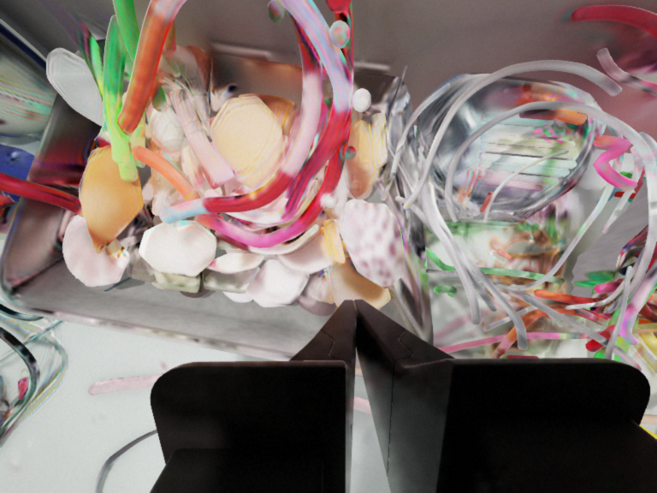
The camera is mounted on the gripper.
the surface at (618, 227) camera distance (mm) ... 147
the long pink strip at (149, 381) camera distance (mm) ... 166
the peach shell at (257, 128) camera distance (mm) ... 159
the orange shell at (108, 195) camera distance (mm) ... 152
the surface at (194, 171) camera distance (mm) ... 153
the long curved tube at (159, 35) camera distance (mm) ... 110
